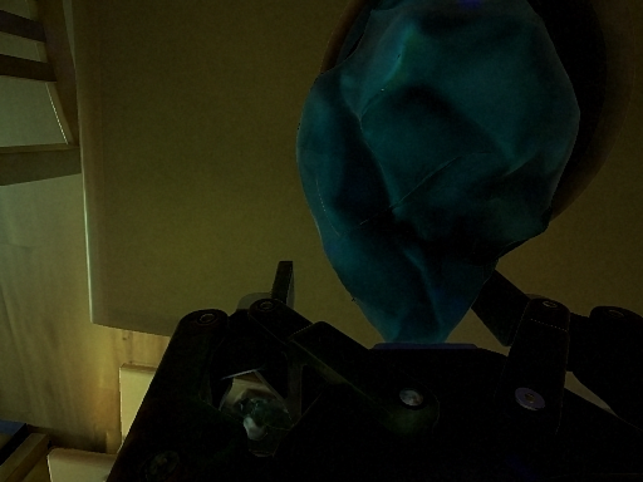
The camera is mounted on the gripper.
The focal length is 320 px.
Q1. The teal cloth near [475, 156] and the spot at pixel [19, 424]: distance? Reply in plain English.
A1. The segment joining the teal cloth near [475, 156] and the spot at pixel [19, 424] has a length of 194.9 centimeters.

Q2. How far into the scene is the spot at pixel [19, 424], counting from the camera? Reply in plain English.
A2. Relative to the camera, the spot at pixel [19, 424] sits at a depth of 132.0 centimeters.

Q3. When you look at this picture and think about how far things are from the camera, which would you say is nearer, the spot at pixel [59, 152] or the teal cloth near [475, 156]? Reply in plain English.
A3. In the depth comparison of the spot at pixel [59, 152] and the teal cloth near [475, 156], the closer one is the teal cloth near [475, 156].

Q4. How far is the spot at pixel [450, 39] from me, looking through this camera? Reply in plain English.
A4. The estimated depth of the spot at pixel [450, 39] from the camera is 6.9 centimeters.

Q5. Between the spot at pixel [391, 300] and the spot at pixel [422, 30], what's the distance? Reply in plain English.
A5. Taking depth into account, the spot at pixel [391, 300] and the spot at pixel [422, 30] are 9.1 centimeters apart.

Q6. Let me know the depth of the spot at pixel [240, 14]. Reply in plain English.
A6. Along the camera's viewing axis, the spot at pixel [240, 14] is 20.8 centimeters out.

